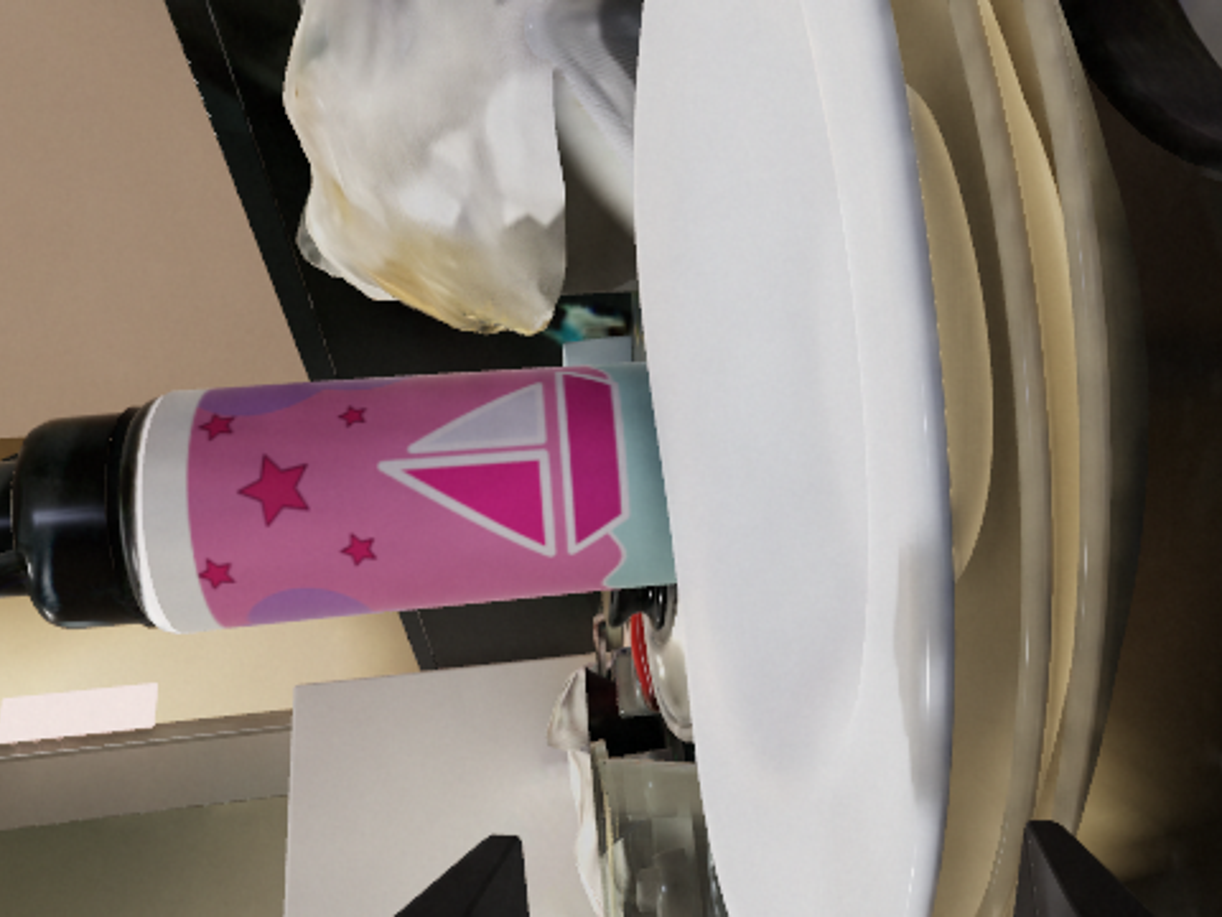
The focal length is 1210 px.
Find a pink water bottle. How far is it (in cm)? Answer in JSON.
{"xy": [546, 508], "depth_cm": 34.3}
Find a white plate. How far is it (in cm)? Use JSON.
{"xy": [856, 490], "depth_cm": 25.3}
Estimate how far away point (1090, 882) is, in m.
0.094
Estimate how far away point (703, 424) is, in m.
0.306
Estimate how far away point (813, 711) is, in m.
0.238
